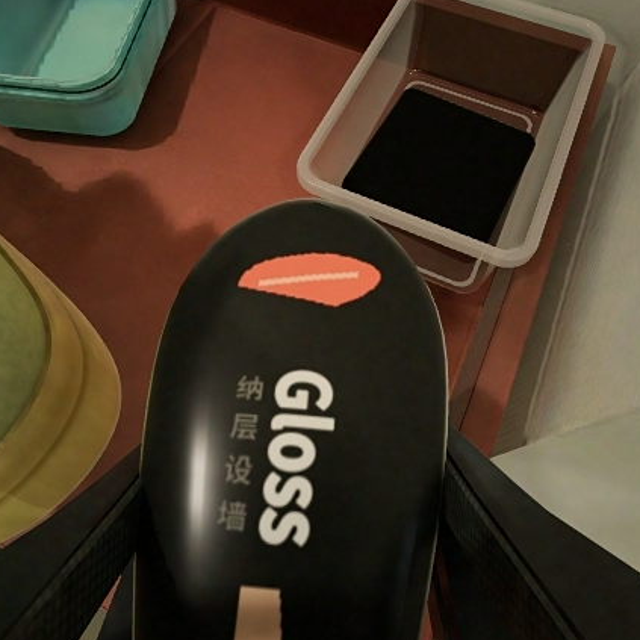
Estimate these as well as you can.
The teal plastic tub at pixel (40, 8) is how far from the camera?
36.0 cm
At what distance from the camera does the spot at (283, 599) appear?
6.4 cm
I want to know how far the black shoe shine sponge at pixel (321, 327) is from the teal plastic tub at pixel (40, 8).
43.1 cm
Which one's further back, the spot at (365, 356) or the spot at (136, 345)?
the spot at (136, 345)
